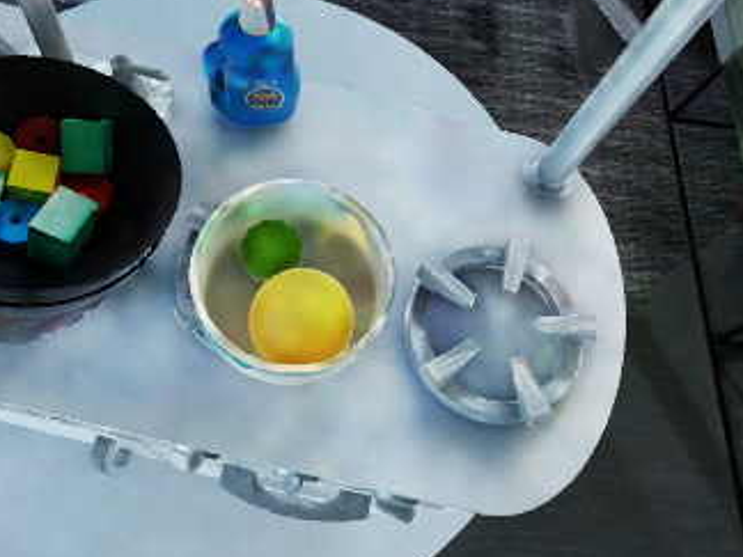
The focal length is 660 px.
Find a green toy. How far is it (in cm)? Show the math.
Location: (271, 237)
Opposite edges: (240, 261), (299, 236)
Span in the image = sqrt((299 - 240)^2 + (261 - 236)^2) = 64 px
True span: about 4.1 cm
Depth = focal length * true span / span in the image = 660 * 4.1 / 64 = 42.3 cm
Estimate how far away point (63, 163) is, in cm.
44.8
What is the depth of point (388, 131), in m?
0.551
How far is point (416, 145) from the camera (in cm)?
54.9
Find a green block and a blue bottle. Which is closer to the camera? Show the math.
Green block: at (60, 228), depth: about 40.8 cm
Blue bottle: at (239, 69), depth: about 46.2 cm
Compare the depths: 40.8 < 46.2
Closer: green block
